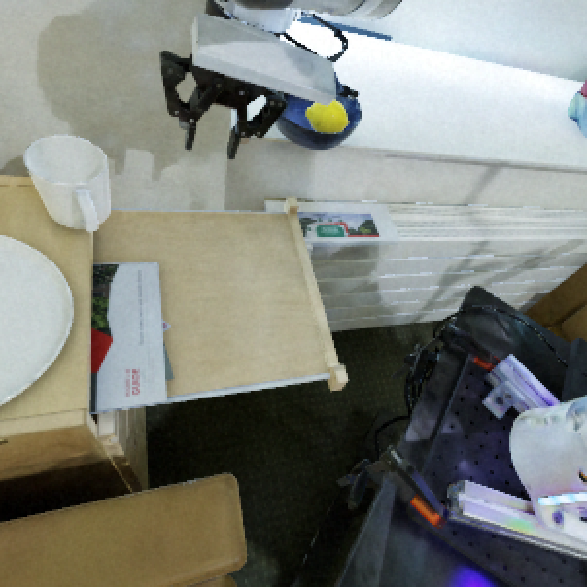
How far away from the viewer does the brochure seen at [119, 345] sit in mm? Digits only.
606
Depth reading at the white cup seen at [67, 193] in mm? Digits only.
591
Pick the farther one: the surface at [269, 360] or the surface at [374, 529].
surface at [269, 360]
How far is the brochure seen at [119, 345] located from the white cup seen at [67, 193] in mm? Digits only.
206
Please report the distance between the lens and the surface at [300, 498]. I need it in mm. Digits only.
1169
